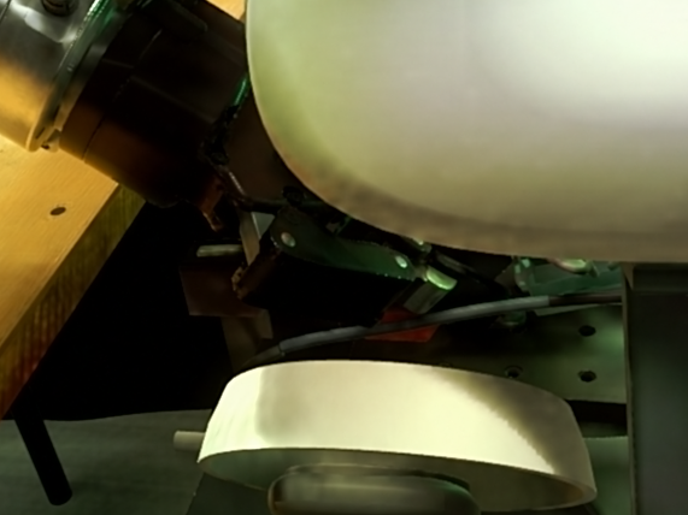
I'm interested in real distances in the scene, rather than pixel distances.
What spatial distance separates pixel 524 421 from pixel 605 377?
0.571ft

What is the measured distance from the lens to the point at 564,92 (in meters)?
0.146

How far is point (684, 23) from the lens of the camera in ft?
0.460

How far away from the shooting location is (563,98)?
0.146 meters

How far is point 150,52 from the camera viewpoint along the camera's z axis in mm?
302

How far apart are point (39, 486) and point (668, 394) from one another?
4.696 ft

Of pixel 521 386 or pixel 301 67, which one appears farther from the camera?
pixel 521 386

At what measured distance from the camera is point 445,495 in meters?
0.206

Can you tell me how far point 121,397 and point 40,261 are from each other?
1099mm

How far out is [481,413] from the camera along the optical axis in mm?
172

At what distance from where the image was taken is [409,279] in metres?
0.320

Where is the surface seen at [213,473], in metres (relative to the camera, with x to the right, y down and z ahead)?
(-0.030, 0.050, 0.212)

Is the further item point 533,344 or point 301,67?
point 533,344

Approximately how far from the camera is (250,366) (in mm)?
369

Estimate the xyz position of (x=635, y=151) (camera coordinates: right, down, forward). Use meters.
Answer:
(0.044, -0.016, 0.145)

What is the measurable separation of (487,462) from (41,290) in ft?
1.005

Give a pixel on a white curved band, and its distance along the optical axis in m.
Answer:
[521, 445], 0.173 m
